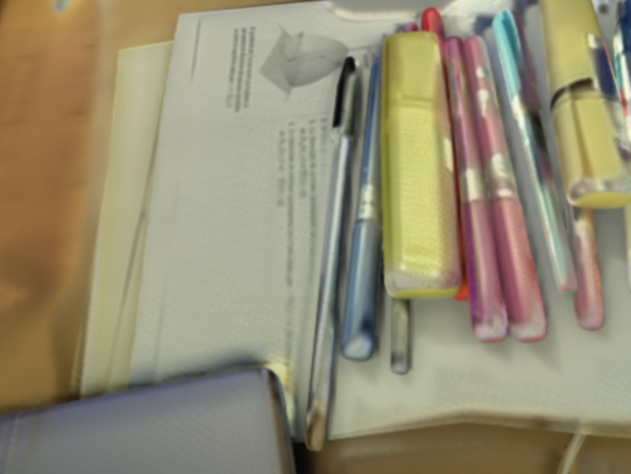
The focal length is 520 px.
How far is the pink marker @ (485,267) from the cream paper sheet @ (127,254) (centimetres)? 14.6 centimetres
How far is the pink marker @ (485,267) from where the picture was taken (centimetres)? 18.3 centimetres
Next, the distance between the yellow highlighter @ (567,44) and the spot at pixel (382,218). [centimetres] 10.4 centimetres
How far is the spot at pixel (202,315) away from the spot at pixel (233,203) (centimetres)? 5.1 centimetres
Report the depth value at the yellow highlighter @ (567,44). [centimetres] 20.8 centimetres
